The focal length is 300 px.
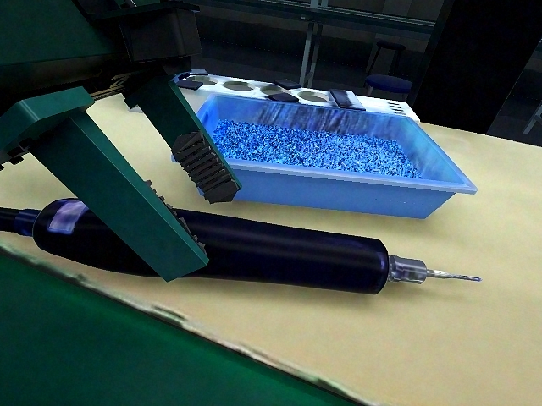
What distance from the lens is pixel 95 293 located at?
17.0 cm

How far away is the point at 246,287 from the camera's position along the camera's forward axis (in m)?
0.182

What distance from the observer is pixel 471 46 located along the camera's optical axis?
48.0 centimetres

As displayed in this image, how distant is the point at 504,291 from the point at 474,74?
0.445 metres

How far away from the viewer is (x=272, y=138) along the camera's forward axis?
0.997 ft

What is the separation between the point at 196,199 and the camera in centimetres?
24.5

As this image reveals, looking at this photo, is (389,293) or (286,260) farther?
(389,293)

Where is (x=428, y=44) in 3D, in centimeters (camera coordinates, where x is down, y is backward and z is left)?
(-30.9, -58.2, -30.8)

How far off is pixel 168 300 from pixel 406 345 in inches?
5.25

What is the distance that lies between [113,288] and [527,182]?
1.368 feet

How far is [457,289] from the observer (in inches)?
7.79

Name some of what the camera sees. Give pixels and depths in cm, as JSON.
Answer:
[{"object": "stool", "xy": [389, 85], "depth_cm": 181.0}, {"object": "black power screwdriver", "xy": [344, 259], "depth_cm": 16.7}, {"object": "blue tray", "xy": [306, 116], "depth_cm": 32.8}]

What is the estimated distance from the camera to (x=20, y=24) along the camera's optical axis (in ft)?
0.282

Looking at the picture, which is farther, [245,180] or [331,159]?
[331,159]

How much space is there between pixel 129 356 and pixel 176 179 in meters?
0.151

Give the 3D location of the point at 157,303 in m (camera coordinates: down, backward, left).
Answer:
(0.056, -0.167, 0.063)

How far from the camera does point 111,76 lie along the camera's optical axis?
0.399 feet

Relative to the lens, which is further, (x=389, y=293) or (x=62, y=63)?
(x=389, y=293)
